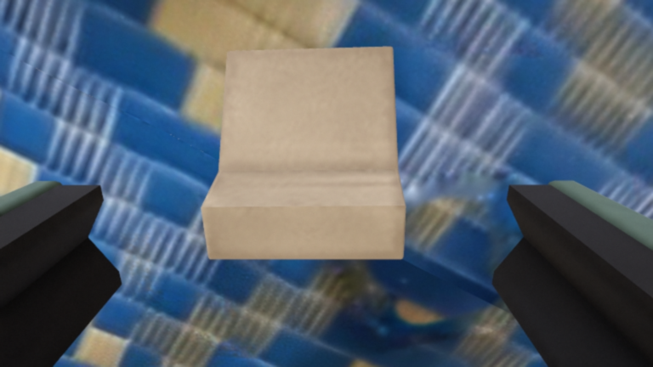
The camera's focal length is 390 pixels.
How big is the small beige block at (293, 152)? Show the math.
True size ≈ 4.8 cm
Edges: (219, 152), (397, 152)
Apparent size = 397 - 219 = 178 px
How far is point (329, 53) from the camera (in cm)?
11.0
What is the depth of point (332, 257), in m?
0.093
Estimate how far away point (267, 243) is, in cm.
9.3
